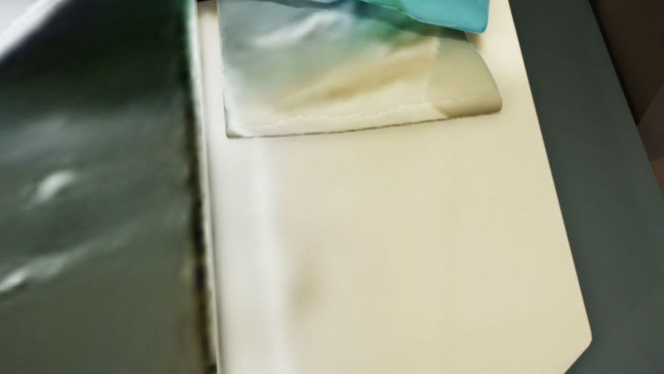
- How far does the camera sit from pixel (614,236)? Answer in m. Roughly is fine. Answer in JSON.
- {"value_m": 0.16}
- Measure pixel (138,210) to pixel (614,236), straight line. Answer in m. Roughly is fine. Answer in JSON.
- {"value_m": 0.11}
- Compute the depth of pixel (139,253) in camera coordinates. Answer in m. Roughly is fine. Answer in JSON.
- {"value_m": 0.11}
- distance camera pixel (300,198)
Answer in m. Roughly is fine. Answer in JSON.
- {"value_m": 0.13}
